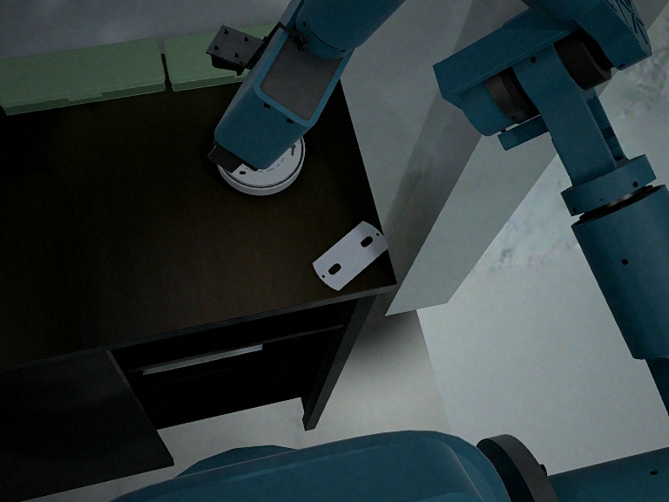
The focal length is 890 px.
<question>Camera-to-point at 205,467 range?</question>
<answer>I'd estimate 175.9 cm.</answer>
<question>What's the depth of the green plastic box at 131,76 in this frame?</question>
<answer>Looks like 102.8 cm.</answer>
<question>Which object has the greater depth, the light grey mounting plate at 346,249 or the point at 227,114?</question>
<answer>The light grey mounting plate at 346,249 is farther.</answer>
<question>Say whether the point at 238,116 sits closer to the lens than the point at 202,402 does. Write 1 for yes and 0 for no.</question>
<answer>1</answer>
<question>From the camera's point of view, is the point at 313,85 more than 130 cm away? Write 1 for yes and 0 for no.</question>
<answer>0</answer>
